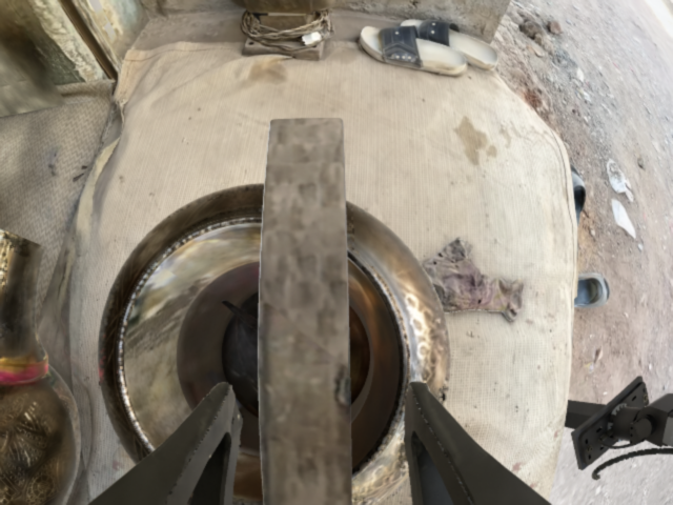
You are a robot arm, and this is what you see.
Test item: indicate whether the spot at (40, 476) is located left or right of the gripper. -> Left
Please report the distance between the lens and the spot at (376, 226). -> 6.5 inches
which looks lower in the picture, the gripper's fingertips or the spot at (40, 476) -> The spot at (40, 476)
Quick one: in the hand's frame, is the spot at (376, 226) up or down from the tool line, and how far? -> Up 0.6 inches
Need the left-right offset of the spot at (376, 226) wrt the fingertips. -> Right 1.1 inches
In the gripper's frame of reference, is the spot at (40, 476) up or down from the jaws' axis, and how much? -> Down 10.6 inches
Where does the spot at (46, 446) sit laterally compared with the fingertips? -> Left 13.8 inches
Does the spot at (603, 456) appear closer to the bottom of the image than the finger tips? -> Yes
